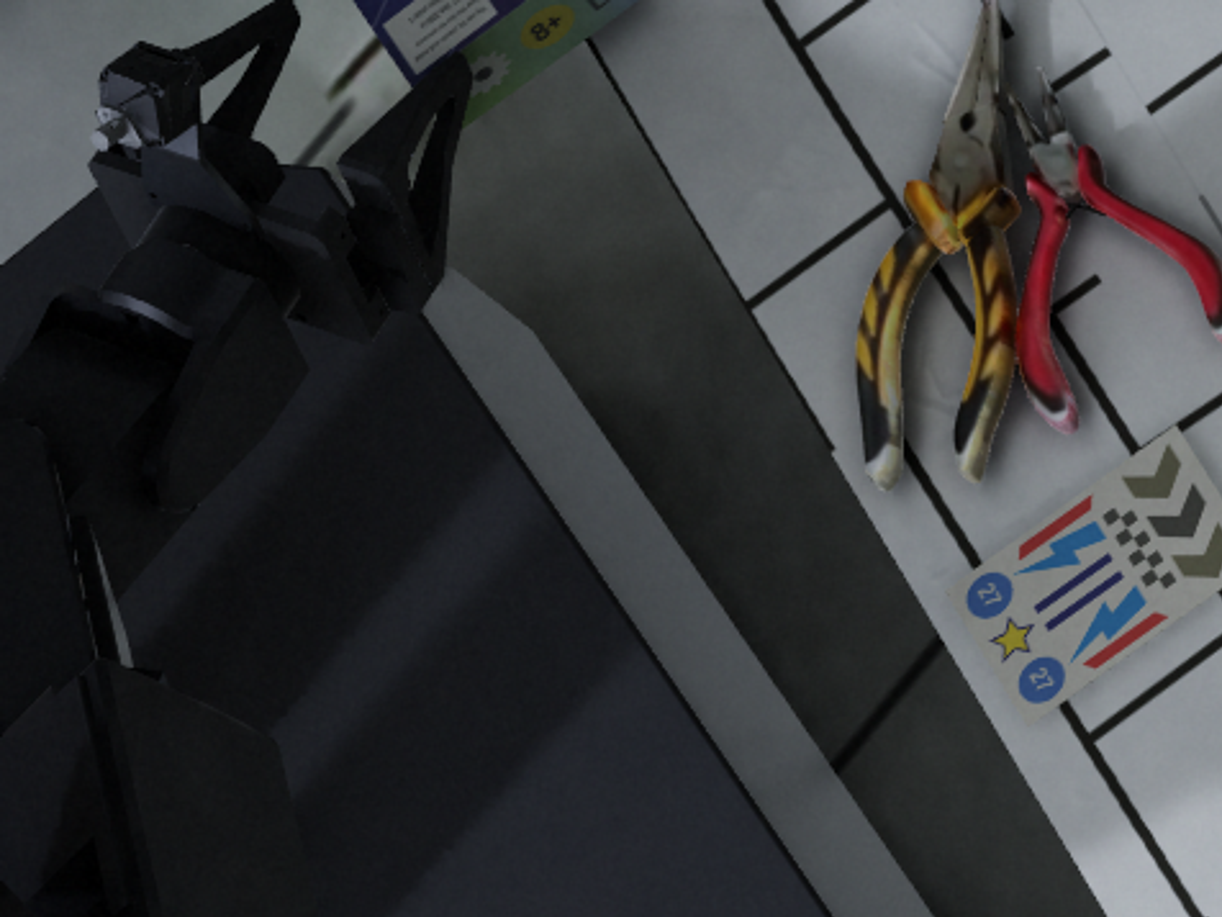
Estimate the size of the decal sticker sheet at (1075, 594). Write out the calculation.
Real size ≈ 9.9 cm
Opposite edges: (986, 659), (1219, 491)
Apparent size = √((1219 - 986)² + (659 - 491)²) = 287 px
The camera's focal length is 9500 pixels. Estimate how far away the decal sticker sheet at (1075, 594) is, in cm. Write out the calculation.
Distance = focal length · real size / apparent size = 9500 · 9.9 / 287 = 327.7 cm
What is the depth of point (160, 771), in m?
3.086
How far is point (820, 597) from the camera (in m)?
4.052
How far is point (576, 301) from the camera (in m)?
4.134
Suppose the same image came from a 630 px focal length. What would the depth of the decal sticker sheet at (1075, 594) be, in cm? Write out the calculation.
Distance = focal length · real size / apparent size = 630 · 9.9 / 287 = 21.7 cm
